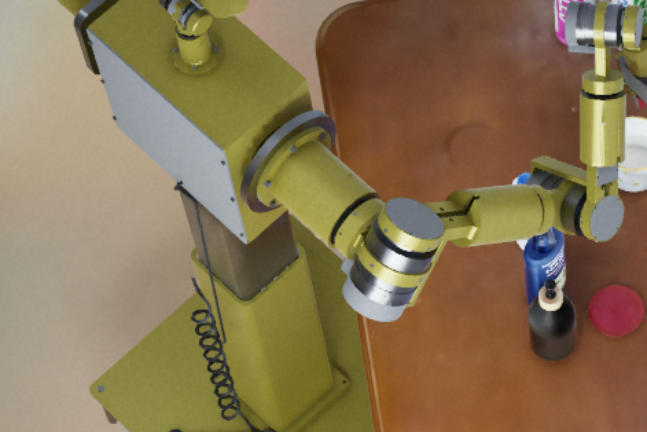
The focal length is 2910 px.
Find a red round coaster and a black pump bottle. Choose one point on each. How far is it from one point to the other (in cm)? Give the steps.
Red round coaster: pixel (607, 301), depth ≈ 472.1 cm
Black pump bottle: pixel (559, 333), depth ≈ 459.1 cm
Gap in the image plane ≈ 9.6 cm
Depth gap = 472.1 − 459.1 = 13.0 cm
Distance = √(gap in the image plane² + depth gap²) = √(9.6² + 13.0²) = 16.2 cm
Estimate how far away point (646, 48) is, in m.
4.180
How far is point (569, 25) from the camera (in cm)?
414.3
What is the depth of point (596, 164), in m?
4.213
